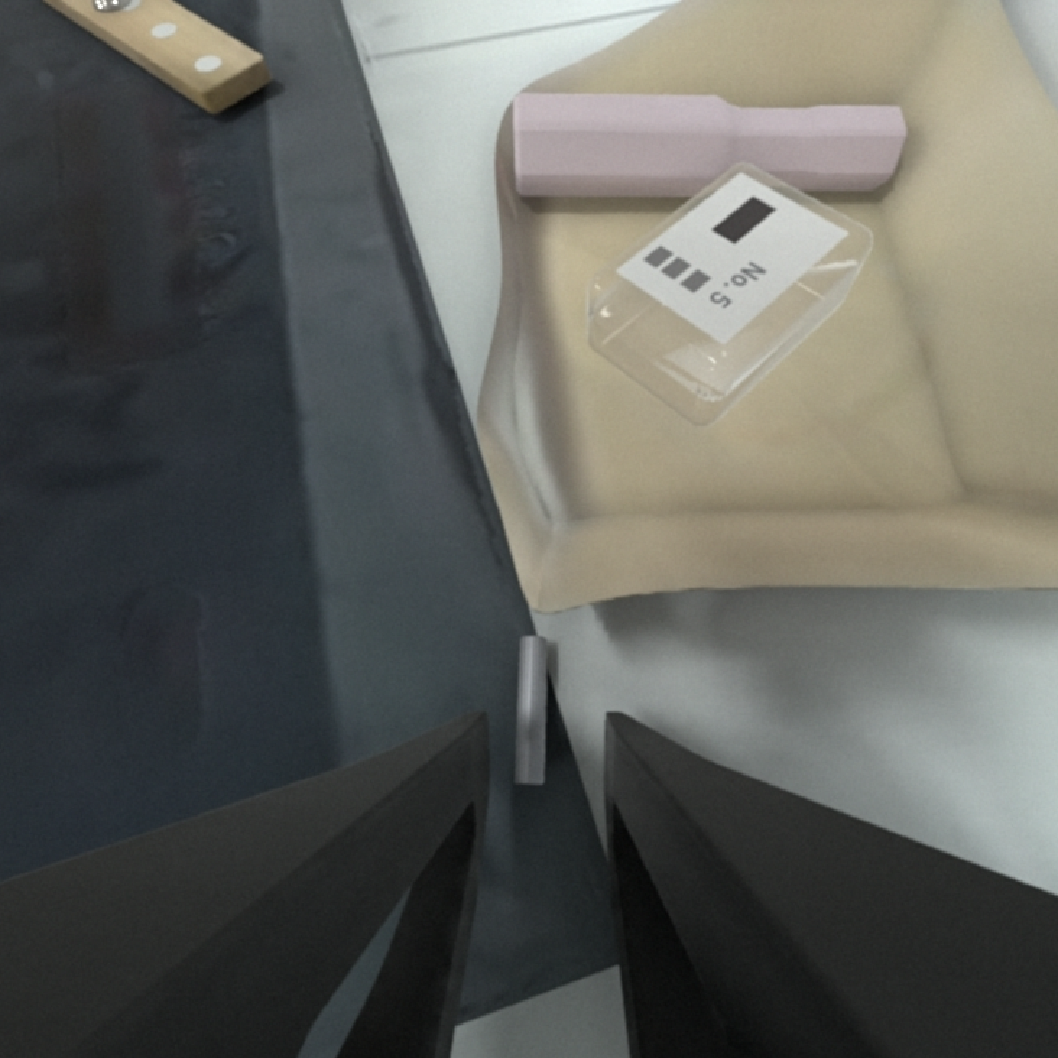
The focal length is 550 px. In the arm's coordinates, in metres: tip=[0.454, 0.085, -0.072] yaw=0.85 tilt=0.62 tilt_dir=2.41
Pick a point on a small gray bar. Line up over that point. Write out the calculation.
Small gray bar: pixel (535, 749)
Where the gripper would land: (548, 751)
Error right in the image ≈ -0.001 m
Error up in the image ≈ 0.000 m
Image right, in the arm's axes = (cos(yaw), sin(yaw)) = (cos(0.85), sin(0.85)) = (0.660, 0.751)
Image up, in the arm's axes = (-sin(yaw), cos(yaw)) = (-0.751, 0.660)
Move = error right × image right + error up × image up = -0.001 × (0.660, 0.751) + 0.000 × (-0.751, 0.660) = (-0.001, -0.001) m
Target = tip + move = (0.454, 0.085) + (-0.001, -0.001) = (0.453, 0.084) m
Distance to move = √((-0.001)² + (-0.001)²) = 0.001 m
Lined up before moving (within 0.02 m)? 0.001 < 0.02, so yes
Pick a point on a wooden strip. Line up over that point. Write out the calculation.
Wooden strip: pixel (192, 55)
Where the gripper would land: (548, 751)
Error right in the image ≈ -0.111 m
Error up in the image ≈ 0.206 m
Image right, in the arm's axes = (cos(yaw), sin(yaw)) = (cos(0.85), sin(0.85)) = (0.660, 0.751)
Image up, in the arm's axes = (-sin(yaw), cos(yaw)) = (-0.751, 0.660)
Move = error right × image right + error up × image up = -0.111 × (0.660, 0.751) + 0.206 × (-0.751, 0.660) = (-0.228, 0.053) m
Target = tip + move = (0.454, 0.085) + (-0.228, 0.053) = (0.226, 0.138) m
Distance to move = √((-0.228)² + 0.053²) = 0.234 m
Lined up before moving (within 0.02 m)? 0.234 ≥ 0.02, so no
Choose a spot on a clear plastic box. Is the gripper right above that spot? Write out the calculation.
Clear plastic box: pixel (721, 281)
Where the gripper would land: (548, 751)
Error right in the image ≈ 0.037 m
Error up in the image ≈ 0.094 m
Image right, in the arm's axes = (cos(yaw), sin(yaw)) = (cos(0.85), sin(0.85)) = (0.660, 0.751)
Image up, in the arm's axes = (-sin(yaw), cos(yaw)) = (-0.751, 0.660)
Move = error right × image right + error up × image up = 0.037 × (0.660, 0.751) + 0.094 × (-0.751, 0.660) = (-0.046, 0.090) m
Target = tip + move = (0.454, 0.085) + (-0.046, 0.090) = (0.408, 0.175) m
Distance to move = √((-0.046)² + 0.090²) = 0.101 m
Lined up (within 0.02 m)? 0.101 ≥ 0.02, so no
